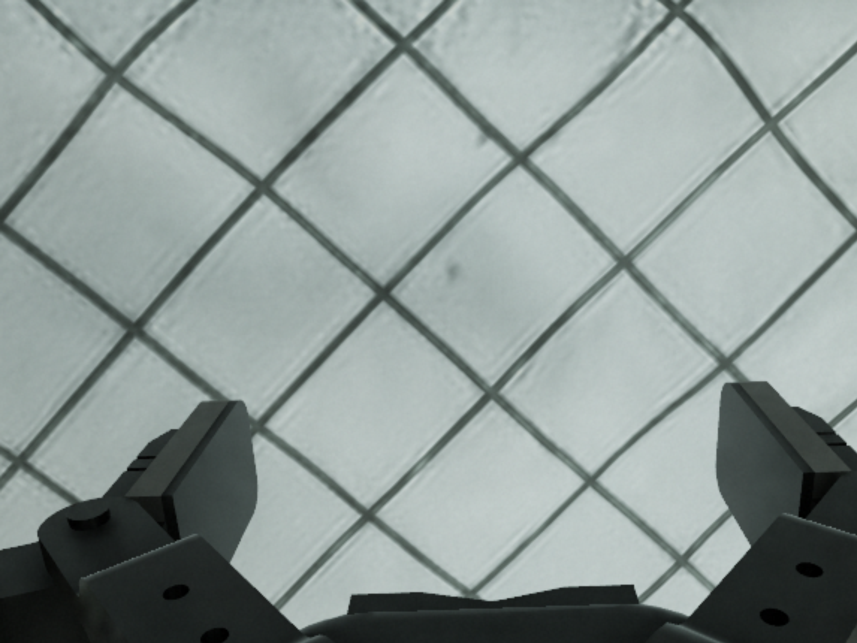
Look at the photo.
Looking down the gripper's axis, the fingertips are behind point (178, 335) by 5.2 centimeters.
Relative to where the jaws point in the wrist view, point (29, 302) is 1.0 centimeters up.
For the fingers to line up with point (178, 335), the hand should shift 7.5 centimeters left.
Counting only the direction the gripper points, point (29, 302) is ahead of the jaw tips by 5.0 centimeters.
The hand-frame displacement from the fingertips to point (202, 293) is 6.9 centimeters left, 1.1 centimeters up and 5.4 centimeters forward.
